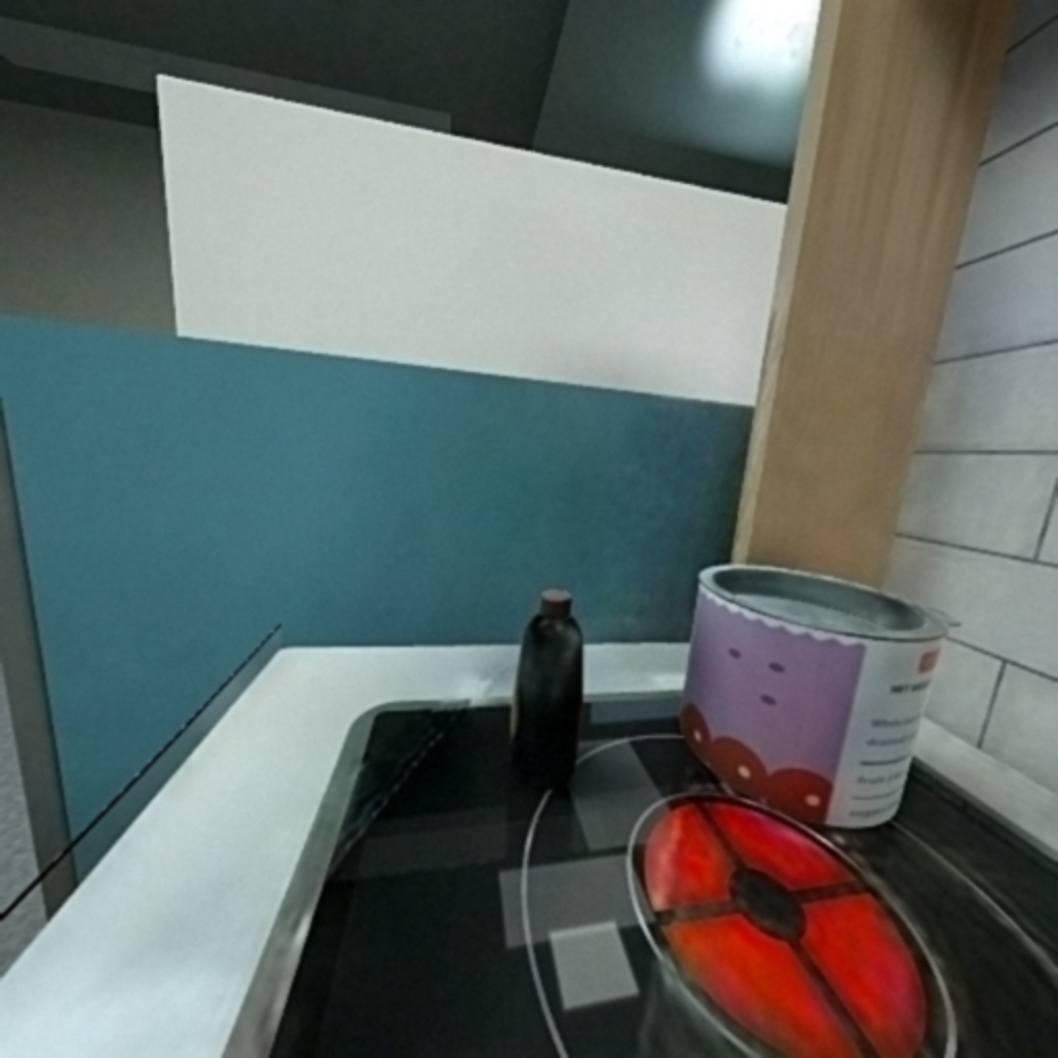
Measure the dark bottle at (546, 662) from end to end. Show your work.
Physical span ≈ 5.5 cm
Edges: (546, 591), (546, 789)
Span in pixels = 789 - 591 = 198 px
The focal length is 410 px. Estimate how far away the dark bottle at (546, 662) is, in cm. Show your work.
Depth = focal length × physical span / span in pixels = 410 × 5.5 / 198 = 11.4 cm
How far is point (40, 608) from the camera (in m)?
0.204
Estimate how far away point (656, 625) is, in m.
0.267
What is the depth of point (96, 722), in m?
0.219
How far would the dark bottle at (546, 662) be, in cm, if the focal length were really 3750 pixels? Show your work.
Depth = focal length × physical span / span in pixels = 3750 × 5.5 / 198 = 104.2 cm
